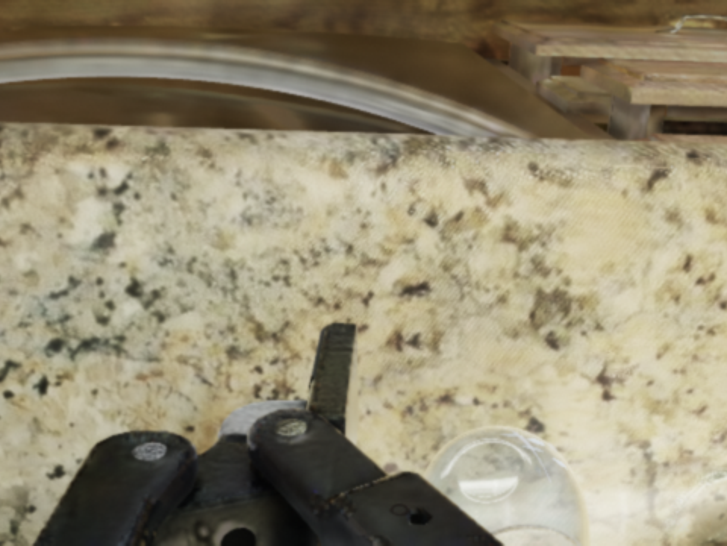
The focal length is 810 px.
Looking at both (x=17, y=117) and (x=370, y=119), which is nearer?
(x=17, y=117)

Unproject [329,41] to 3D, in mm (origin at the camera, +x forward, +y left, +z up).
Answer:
(1008, 42, 285)

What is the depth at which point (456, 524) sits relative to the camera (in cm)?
8.8

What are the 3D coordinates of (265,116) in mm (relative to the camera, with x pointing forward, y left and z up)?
(531, 63, 102)

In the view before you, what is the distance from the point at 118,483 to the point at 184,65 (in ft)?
1.307

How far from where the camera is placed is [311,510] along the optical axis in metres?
0.099

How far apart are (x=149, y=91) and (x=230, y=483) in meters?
0.531

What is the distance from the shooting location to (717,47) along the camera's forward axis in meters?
0.878

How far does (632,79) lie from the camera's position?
59.4 centimetres

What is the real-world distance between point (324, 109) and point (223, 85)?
0.118m

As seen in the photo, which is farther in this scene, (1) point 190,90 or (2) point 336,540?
(1) point 190,90

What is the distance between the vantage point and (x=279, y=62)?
46.8cm

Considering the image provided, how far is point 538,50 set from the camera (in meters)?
0.868

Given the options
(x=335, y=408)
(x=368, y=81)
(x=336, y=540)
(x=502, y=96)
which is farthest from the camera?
(x=502, y=96)

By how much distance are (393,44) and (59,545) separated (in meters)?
0.989

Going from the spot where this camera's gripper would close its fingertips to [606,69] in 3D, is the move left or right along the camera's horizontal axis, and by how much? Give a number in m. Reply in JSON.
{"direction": "right", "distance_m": 0.159}

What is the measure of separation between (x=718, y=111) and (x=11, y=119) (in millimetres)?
491

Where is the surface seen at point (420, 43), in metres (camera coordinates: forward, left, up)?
(1.074, -0.076, 0.304)

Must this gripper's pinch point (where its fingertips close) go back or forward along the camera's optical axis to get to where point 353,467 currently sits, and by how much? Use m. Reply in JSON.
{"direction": "back", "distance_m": 0.064}

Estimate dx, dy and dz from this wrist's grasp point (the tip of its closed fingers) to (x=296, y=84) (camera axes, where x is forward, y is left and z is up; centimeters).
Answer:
(30.2, 7.8, 12.5)

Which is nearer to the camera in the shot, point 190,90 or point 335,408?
point 335,408

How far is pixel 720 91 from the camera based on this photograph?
57.5 centimetres

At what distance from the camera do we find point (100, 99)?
0.565m

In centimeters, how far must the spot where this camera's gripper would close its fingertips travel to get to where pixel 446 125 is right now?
32.3

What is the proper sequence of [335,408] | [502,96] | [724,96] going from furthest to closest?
[502,96] > [724,96] > [335,408]

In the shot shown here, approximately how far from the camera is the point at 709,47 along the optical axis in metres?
0.878

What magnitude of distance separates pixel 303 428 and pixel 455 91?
604mm
